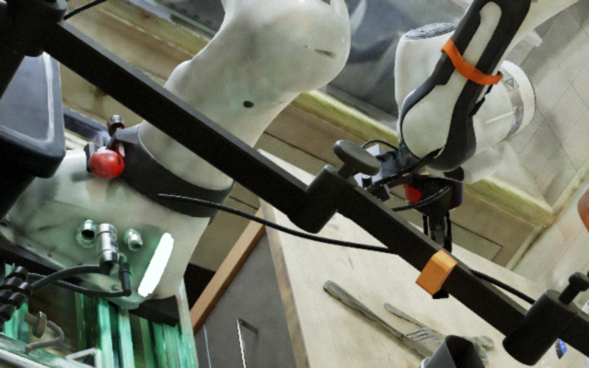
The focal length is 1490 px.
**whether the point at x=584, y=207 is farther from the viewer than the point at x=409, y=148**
Yes.

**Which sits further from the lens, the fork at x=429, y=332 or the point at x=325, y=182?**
The fork at x=429, y=332.

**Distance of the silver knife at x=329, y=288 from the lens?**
1.91 meters.

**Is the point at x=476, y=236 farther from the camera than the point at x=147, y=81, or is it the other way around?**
The point at x=476, y=236.

